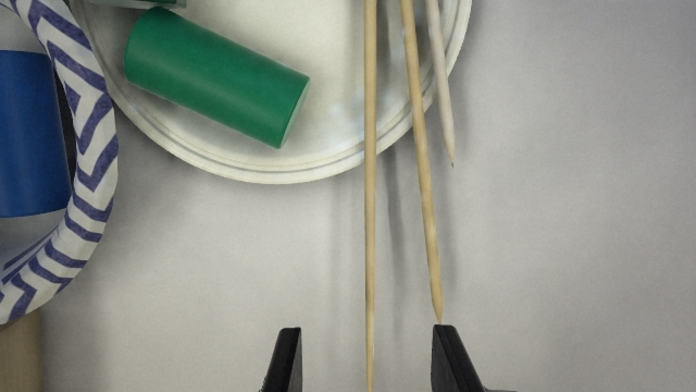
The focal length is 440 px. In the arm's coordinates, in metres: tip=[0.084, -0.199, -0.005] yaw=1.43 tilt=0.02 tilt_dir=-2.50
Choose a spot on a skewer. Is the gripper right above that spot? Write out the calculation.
Skewer: at (371, 253)
Where the gripper would land: (362, 274)
Offset right in the image: about 0.002 m
Offset up in the image: about 0.019 m
Image right, in the arm's axes = (cos(yaw), sin(yaw)) = (cos(1.43), sin(1.43)) = (0.140, 0.990)
Image up, in the arm's axes = (-sin(yaw), cos(yaw)) = (-0.990, 0.140)
Move = offset right * image right + offset up * image up = 0.002 * (0.140, 0.990) + 0.019 * (-0.990, 0.140) = (-0.019, 0.005) m
Target = tip + move = (0.084, -0.199) + (-0.019, 0.005) = (0.065, -0.194) m
Length of the move = sqrt((-0.019)^2 + 0.005^2) = 0.01965 m
Lined up (within 0.02 m)? 0.01965 < 0.02, so yes
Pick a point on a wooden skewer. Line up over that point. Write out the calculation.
Wooden skewer: at (417, 95)
Where the gripper would land: (362, 274)
Offset right in the image: about 0.019 m
Offset up in the image: about 0.077 m
Image right, in the arm's axes = (cos(yaw), sin(yaw)) = (cos(1.43), sin(1.43)) = (0.140, 0.990)
Image up, in the arm's axes = (-sin(yaw), cos(yaw)) = (-0.990, 0.140)
Move = offset right * image right + offset up * image up = 0.019 * (0.140, 0.990) + 0.077 * (-0.990, 0.140) = (-0.074, 0.030) m
Target = tip + move = (0.084, -0.199) + (-0.074, 0.030) = (0.010, -0.169) m
Length of the move = sqrt((-0.074)^2 + 0.030^2) = 0.080 m
Lined up already (within 0.02 m)? 0.080 >= 0.02, so no
